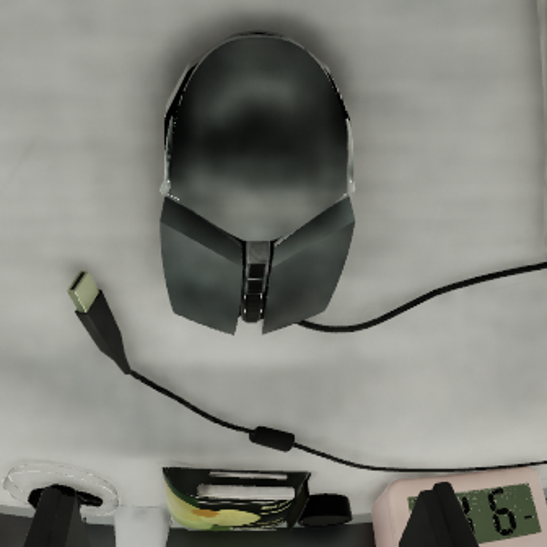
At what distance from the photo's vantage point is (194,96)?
15.1cm

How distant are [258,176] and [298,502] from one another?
304mm

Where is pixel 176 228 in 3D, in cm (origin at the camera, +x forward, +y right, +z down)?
(17.1, -3.0, -1.4)

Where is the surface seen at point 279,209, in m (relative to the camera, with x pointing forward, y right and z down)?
(0.166, 0.002, -0.019)

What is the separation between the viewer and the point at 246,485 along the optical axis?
364 mm

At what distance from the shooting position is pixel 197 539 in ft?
1.350

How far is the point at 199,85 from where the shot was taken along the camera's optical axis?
0.493ft

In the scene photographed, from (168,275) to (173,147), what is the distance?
53 millimetres

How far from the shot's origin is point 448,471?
1.302 ft

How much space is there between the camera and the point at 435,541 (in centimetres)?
10.2

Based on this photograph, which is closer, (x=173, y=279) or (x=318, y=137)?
(x=318, y=137)

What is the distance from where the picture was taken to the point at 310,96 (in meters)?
0.153

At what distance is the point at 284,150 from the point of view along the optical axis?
0.156m

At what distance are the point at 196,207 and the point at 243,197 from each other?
0.048 ft

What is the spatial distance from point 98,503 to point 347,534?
0.197 meters
